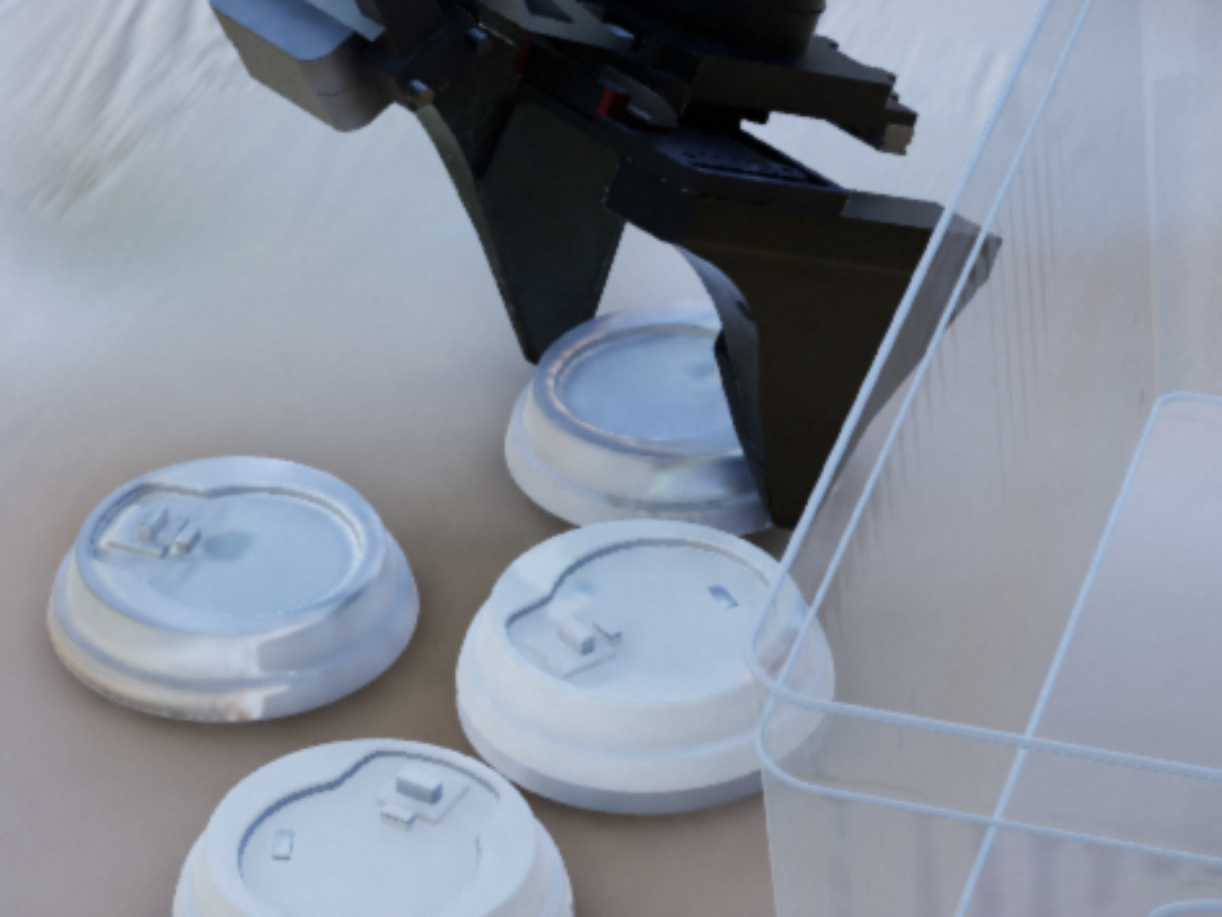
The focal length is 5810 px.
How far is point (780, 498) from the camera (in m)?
1.292
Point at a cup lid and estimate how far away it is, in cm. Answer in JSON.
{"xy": [625, 635], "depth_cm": 124.0}
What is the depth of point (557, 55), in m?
1.235
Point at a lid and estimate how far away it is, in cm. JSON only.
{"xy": [299, 555], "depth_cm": 127.2}
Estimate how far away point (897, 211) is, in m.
1.262
